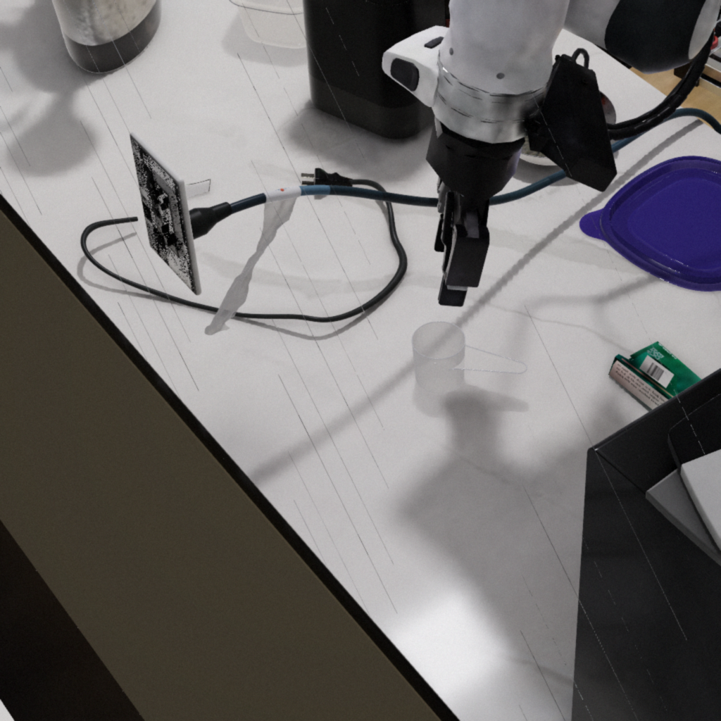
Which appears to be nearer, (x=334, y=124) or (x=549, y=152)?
(x=549, y=152)

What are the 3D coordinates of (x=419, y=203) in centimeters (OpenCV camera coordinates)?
(5.2, -13.9, 159.1)

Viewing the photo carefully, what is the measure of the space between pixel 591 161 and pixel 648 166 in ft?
1.486

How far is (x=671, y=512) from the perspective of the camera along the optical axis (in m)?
1.067

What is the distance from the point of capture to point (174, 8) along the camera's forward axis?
2062 millimetres

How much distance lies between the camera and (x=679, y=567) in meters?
1.097

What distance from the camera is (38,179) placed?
1858mm

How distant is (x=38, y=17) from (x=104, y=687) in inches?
37.80

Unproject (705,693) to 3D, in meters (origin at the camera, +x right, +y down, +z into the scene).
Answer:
(0.219, 0.211, 1.142)

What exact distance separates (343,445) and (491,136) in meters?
0.335

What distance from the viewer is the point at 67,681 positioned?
2.522m

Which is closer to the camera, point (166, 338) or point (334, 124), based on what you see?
point (166, 338)

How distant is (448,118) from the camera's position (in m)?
1.384

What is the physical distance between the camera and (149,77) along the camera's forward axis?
1.972 meters

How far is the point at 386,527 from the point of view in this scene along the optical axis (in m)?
1.509

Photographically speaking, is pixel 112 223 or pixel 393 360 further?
pixel 112 223

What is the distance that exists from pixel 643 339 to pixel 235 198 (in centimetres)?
44.6
